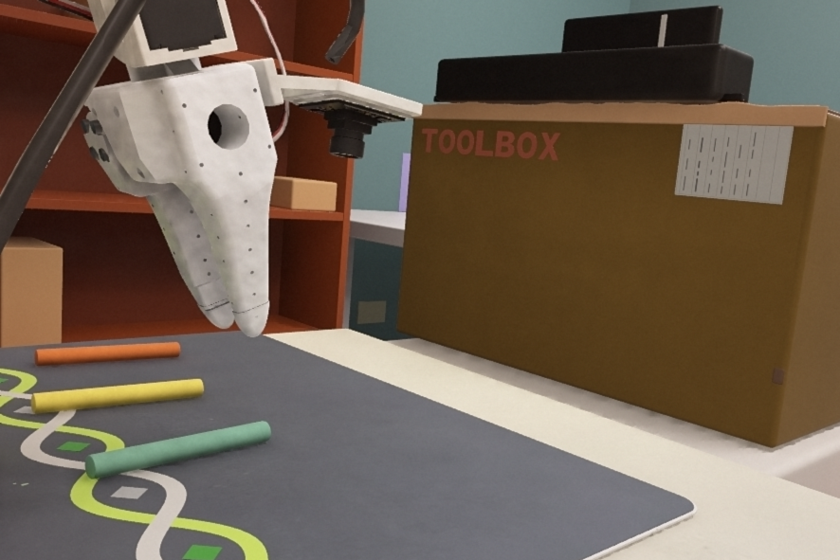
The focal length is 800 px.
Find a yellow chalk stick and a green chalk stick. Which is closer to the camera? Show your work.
Yellow chalk stick: at (75, 403), depth ≈ 38.6 cm
Green chalk stick: at (108, 459), depth ≈ 31.2 cm
Depths: 31.2 < 38.6
Closer to the camera: green chalk stick
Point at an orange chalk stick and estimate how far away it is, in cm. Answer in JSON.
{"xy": [58, 358], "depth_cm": 46.1}
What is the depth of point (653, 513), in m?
0.33
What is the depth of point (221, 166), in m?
0.26
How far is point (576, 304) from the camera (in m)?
0.63
